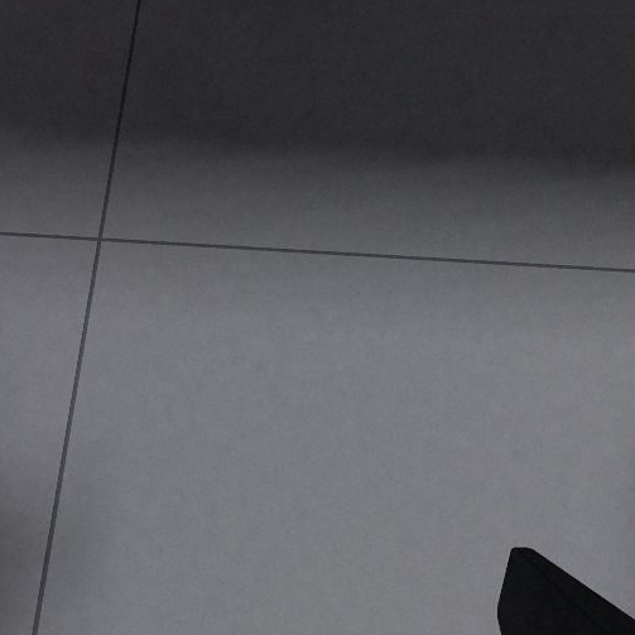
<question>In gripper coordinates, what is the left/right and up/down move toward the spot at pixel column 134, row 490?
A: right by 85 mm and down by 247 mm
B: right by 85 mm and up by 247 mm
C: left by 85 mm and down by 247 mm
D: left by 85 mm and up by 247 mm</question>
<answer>C</answer>
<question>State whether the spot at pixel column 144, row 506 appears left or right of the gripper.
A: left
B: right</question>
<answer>A</answer>
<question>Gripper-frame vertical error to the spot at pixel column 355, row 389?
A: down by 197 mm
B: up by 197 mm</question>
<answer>A</answer>
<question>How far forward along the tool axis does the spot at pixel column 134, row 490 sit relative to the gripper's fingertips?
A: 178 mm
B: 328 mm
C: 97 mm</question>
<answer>B</answer>
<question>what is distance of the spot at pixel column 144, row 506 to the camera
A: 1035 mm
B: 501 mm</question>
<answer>B</answer>
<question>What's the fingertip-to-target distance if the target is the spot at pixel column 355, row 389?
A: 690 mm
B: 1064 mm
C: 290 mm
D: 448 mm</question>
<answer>D</answer>
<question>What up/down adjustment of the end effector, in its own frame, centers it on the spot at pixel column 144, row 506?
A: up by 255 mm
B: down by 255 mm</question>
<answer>B</answer>
